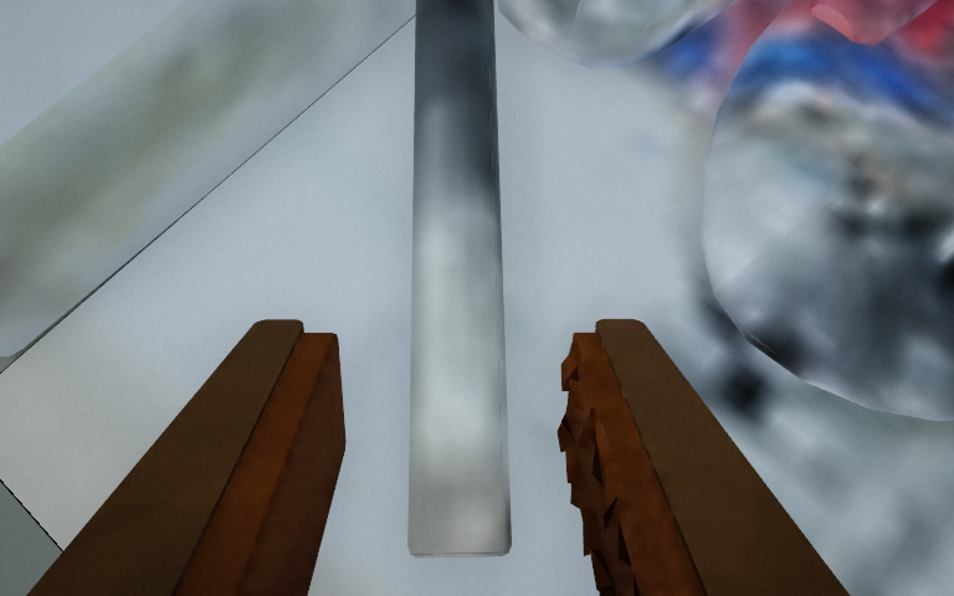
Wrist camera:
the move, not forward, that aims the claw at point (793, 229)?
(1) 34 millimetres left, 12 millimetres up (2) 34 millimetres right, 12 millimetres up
(2)
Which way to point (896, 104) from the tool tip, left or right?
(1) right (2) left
(1)
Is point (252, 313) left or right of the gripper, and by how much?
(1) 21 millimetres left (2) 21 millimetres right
(1)
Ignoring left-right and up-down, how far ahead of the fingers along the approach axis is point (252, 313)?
12 millimetres
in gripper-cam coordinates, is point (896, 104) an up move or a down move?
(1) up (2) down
(1)
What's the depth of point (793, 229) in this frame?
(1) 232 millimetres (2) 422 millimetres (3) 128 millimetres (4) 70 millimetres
(4)
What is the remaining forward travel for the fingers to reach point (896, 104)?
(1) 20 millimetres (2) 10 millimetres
(1)
